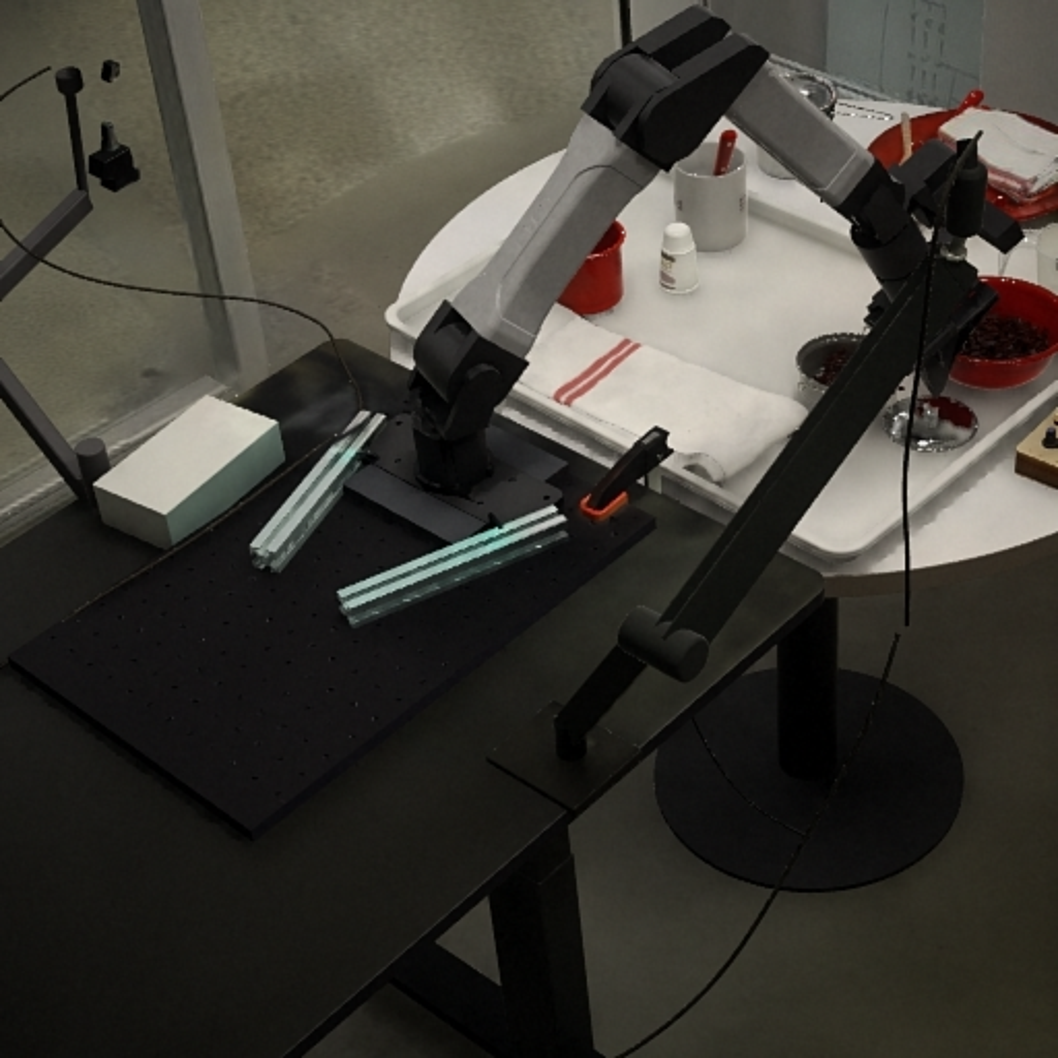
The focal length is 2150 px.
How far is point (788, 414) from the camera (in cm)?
214.1
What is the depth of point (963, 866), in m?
2.659
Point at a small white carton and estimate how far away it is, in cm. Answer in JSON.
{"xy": [199, 451], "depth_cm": 189.5}
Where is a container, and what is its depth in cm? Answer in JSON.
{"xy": [680, 263], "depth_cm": 233.2}
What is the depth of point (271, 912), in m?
1.536
